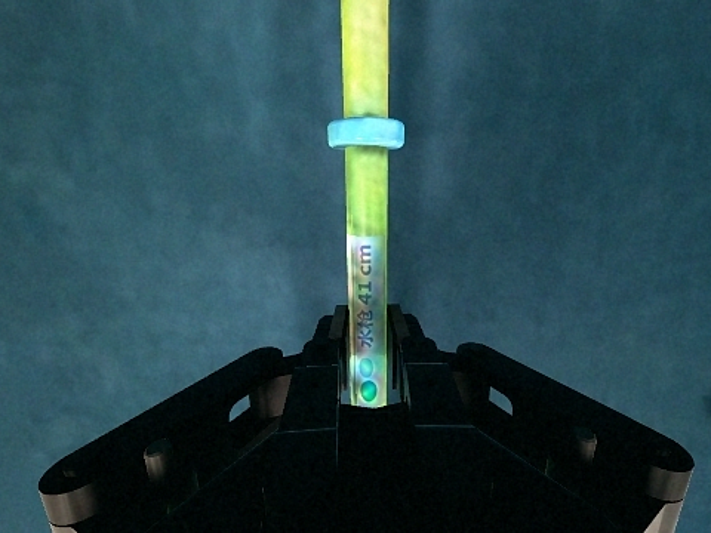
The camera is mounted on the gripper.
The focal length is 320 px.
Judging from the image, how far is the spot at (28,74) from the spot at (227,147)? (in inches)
Just about 4.3 in.
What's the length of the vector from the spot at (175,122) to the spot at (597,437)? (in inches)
Straight line: 9.1 in.
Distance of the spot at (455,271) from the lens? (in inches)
The camera is 8.2 in from the spot at (455,271).
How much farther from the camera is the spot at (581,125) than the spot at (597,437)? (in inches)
4.6 in behind.
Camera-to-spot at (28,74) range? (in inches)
Maybe 7.4 in.
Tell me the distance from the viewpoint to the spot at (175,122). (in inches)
The camera is 7.6 in from the spot at (175,122).
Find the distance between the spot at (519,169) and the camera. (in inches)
Close to 7.5 in.
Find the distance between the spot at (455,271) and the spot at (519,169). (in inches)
Roughly 2.9 in.
